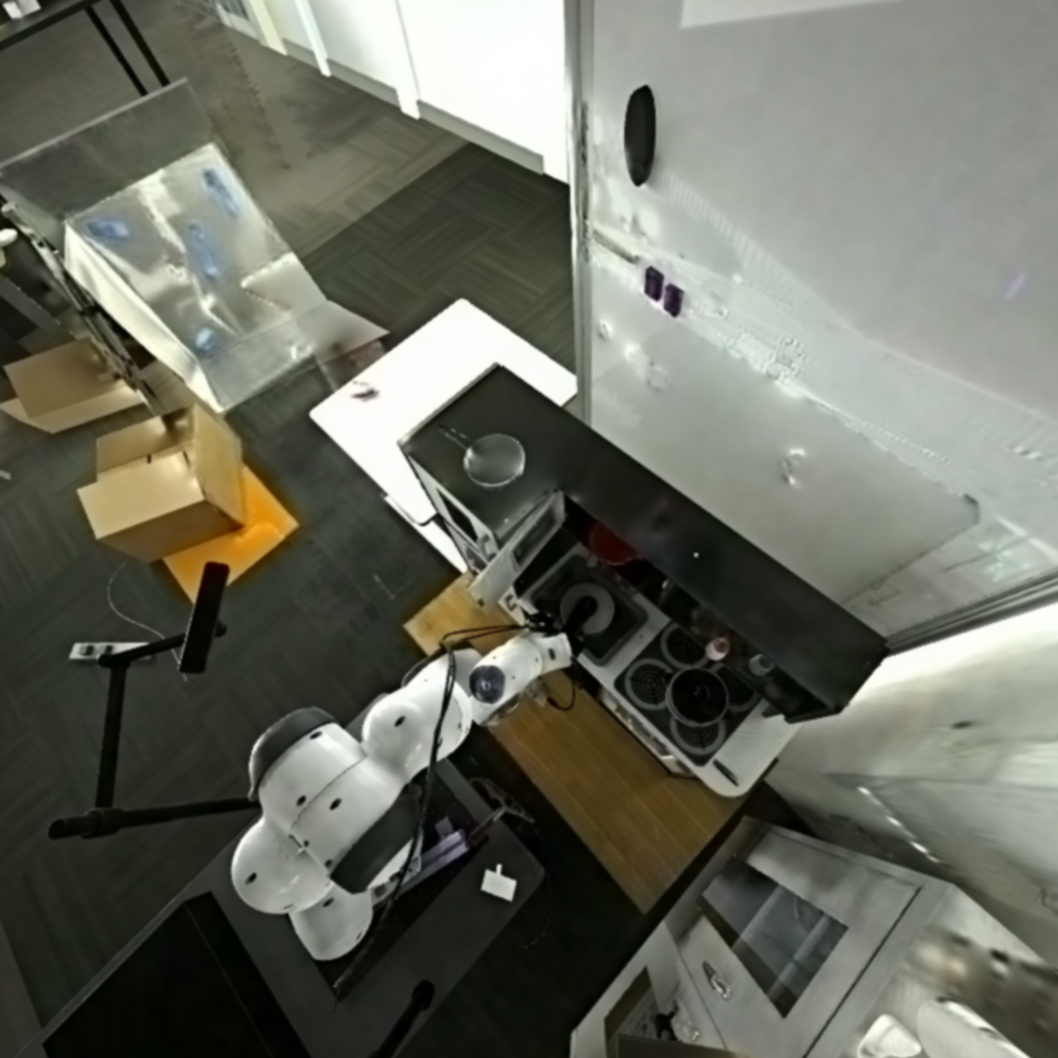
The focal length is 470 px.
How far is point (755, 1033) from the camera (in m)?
0.846
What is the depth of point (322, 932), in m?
0.686
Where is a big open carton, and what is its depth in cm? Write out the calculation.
Pixel: (211, 506)
Edge pixels: (139, 422), (186, 550)
Size in pixels = sqrt((186 - 139)^2 + (550 - 422)^2) = 136 px
Real size: about 68.4 cm
Distance from the camera = focal length * real size / size in pixels = 470 * 68.4 / 136 = 236.4 cm
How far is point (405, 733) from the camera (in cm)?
56.1
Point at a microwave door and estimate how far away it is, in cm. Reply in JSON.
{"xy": [538, 531], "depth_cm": 94.4}
